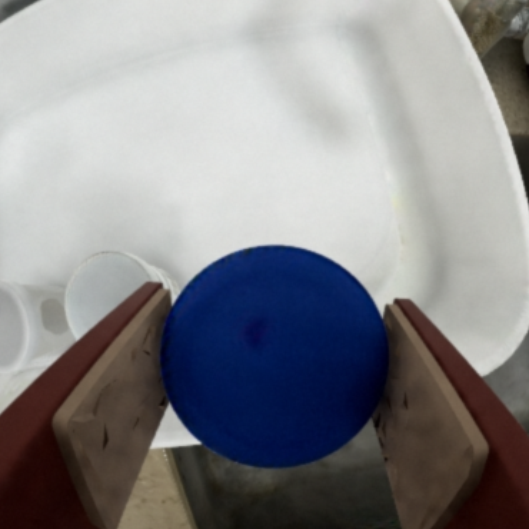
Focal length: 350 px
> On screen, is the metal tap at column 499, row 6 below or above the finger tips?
above
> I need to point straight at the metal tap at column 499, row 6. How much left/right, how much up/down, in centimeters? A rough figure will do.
right: 11 centimetres, then up: 13 centimetres
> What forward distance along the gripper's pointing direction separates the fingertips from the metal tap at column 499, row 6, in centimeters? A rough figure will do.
10 centimetres
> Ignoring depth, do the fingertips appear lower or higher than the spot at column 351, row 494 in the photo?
higher
